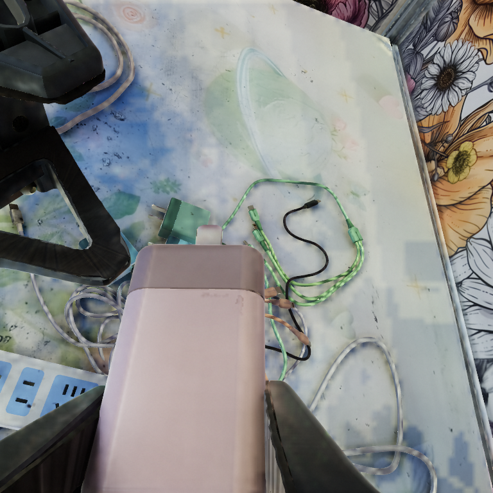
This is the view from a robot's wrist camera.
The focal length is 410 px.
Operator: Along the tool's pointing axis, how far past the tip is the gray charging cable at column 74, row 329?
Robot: 9.9 inches
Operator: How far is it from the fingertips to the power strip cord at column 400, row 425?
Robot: 17.3 inches
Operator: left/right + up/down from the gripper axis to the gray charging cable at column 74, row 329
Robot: 5.4 inches to the left, then 5.1 inches down
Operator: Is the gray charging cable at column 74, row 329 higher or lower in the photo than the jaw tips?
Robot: higher
